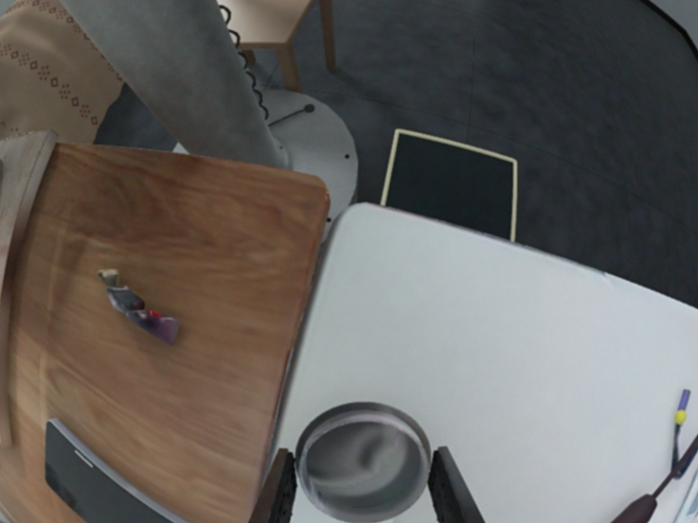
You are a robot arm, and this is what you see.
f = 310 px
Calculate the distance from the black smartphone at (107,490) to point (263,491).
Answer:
They're about 17.2 cm apart.
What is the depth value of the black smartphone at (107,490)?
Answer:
Its depth is about 13.3 cm.
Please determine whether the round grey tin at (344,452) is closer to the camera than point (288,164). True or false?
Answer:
True
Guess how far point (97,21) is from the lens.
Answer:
Around 17.2 cm.
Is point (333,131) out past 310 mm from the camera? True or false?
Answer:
True
